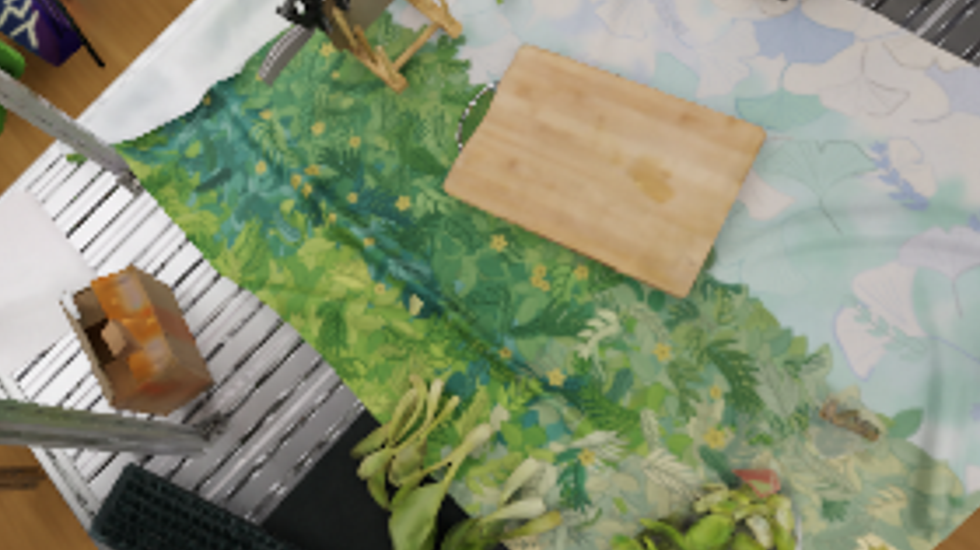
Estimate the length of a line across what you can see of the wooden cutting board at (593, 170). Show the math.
True size ≈ 24.1 cm
Edges: (560, 244), (634, 81)
Size in pixels = sqrt((634 - 560)^2 + (244 - 81)^2) = 179 px
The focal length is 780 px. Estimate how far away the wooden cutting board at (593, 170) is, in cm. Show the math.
Depth = focal length * true size / size in pixels = 780 * 24.1 / 179 = 105.0 cm
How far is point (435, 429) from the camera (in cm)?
98.3
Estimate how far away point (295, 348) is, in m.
1.075
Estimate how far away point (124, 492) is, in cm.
104.3
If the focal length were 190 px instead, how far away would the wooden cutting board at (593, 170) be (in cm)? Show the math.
Depth = focal length * true size / size in pixels = 190 * 24.1 / 179 = 25.6 cm
